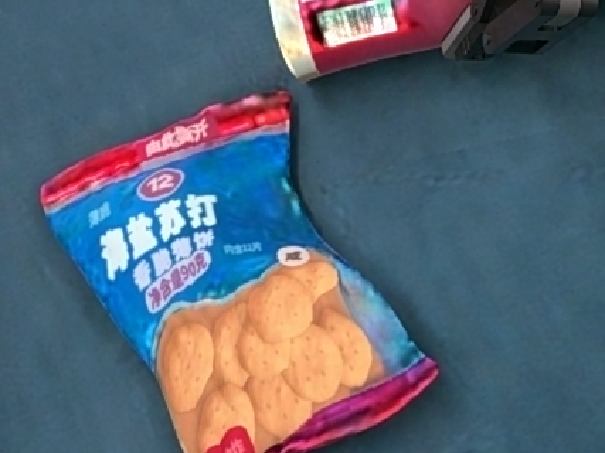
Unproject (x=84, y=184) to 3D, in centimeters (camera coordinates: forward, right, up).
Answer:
(90.7, -9.9, 1.9)

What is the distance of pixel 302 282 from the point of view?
0.834 m

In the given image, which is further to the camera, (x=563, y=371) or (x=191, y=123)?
(x=191, y=123)

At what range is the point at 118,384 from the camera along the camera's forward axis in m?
0.880

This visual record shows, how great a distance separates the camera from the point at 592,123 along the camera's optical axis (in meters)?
0.873

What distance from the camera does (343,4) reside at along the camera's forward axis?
34.00 inches

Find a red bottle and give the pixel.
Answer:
(313, 33)

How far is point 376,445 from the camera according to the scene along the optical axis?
2.764 ft

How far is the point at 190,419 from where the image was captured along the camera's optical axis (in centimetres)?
84.7

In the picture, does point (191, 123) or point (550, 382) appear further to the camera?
point (191, 123)

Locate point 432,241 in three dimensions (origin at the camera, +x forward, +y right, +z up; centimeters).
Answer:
(87.0, 5.7, -0.7)

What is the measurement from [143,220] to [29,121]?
10.0cm

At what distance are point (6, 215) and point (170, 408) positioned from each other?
133mm

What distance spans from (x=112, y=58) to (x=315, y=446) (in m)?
0.228

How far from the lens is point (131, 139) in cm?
92.3

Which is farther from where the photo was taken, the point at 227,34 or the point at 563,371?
the point at 227,34

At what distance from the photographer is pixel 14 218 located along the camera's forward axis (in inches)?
36.28

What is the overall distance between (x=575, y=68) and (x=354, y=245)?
127 mm
